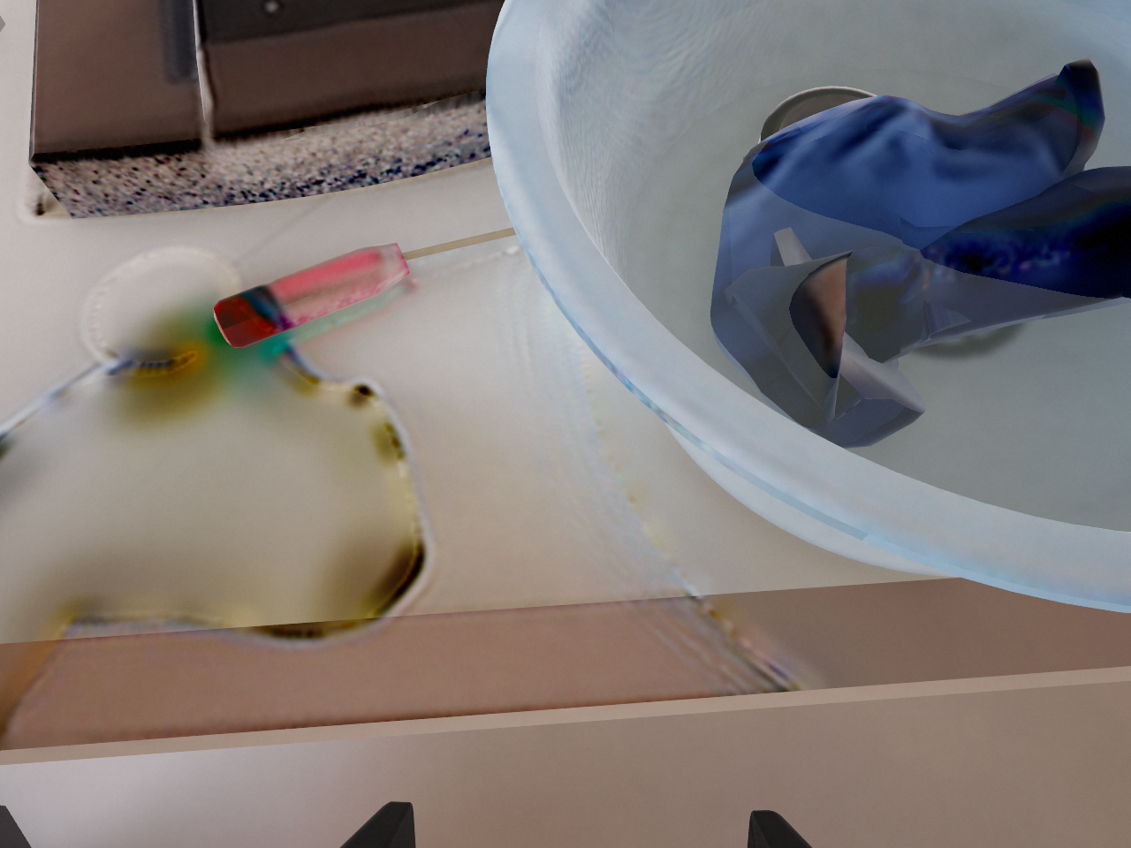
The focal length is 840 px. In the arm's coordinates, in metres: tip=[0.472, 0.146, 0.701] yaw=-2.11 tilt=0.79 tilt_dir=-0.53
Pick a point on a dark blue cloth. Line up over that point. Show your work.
Dark blue cloth: at (1033, 230)
Spot straight below the gripper: below the picture
Gap right in the picture ≈ 0.125 m
Gap up in the picture ≈ 0.160 m
Picture right, in the arm's axes = (cos(yaw), sin(yaw)) = (cos(-2.11), sin(-2.11)) = (-0.513, -0.858)
Picture up, in the arm's axes = (-sin(yaw), cos(yaw)) = (0.858, -0.513)
Move = gap right · picture right + gap up · picture up = 0.125 · (-0.513, -0.858) + 0.160 · (0.858, -0.513) = (0.073, -0.189) m
Goal = tip + move = (0.472, 0.146) + (0.073, -0.189) = (0.545, -0.043) m
Length of the move = √(0.073² + (-0.189)²) = 0.203 m
Lined up before moving (within 0.02 m)? 0.203 ≥ 0.02, so no
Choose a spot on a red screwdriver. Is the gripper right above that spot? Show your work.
Red screwdriver: at (368, 278)
Spot straight below the gripper: below the picture
Gap right in the picture ≈ -0.082 m
Gap up in the picture ≈ 0.188 m
Picture right, in the arm's axes = (cos(yaw), sin(yaw)) = (cos(-2.11), sin(-2.11)) = (-0.513, -0.858)
Picture up, in the arm's axes = (-sin(yaw), cos(yaw)) = (0.858, -0.513)
Move = gap right · picture right + gap up · picture up = -0.082 · (-0.513, -0.858) + 0.188 · (0.858, -0.513) = (0.203, -0.026) m
Goal = tip + move = (0.472, 0.146) + (0.203, -0.026) = (0.675, 0.120) m
Length of the move = √(0.203² + (-0.026)²) = 0.205 m
Lined up (within 0.02 m)? 0.205 ≥ 0.02, so no
